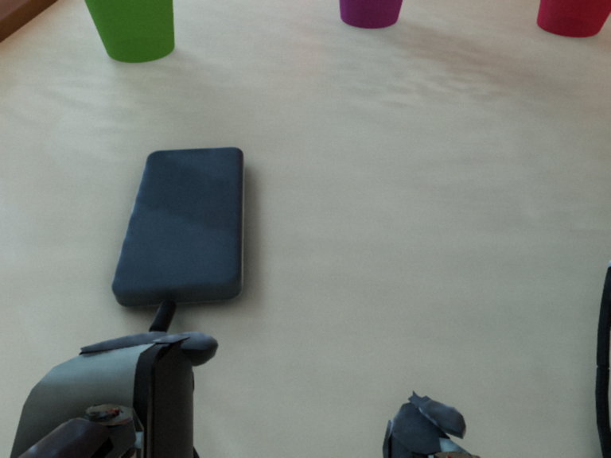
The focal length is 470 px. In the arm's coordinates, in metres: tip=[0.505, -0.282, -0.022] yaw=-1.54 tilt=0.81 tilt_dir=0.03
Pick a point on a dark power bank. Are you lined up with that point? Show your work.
Dark power bank: at (190, 208)
Where the gripper would land if lowered straight down: below the picture
Offset right in the picture ≈ -0.055 m
Offset up in the picture ≈ 0.127 m
Picture right, in the arm's axes = (cos(yaw), sin(yaw)) = (cos(-1.54), sin(-1.54)) = (0.031, -1.000)
Picture up, in the arm's axes = (-sin(yaw), cos(yaw)) = (1.000, 0.031)
Move = offset right × picture right + offset up × picture up = -0.055 × (0.031, -1.000) + 0.127 × (1.000, 0.031) = (0.125, 0.059) m
Goal = tip + move = (0.505, -0.282) + (0.125, 0.059) = (0.630, -0.223) m
Length of the move = √(0.125² + 0.059²) = 0.138 m
Lined up (within 0.02 m)? 0.138 ≥ 0.02, so no
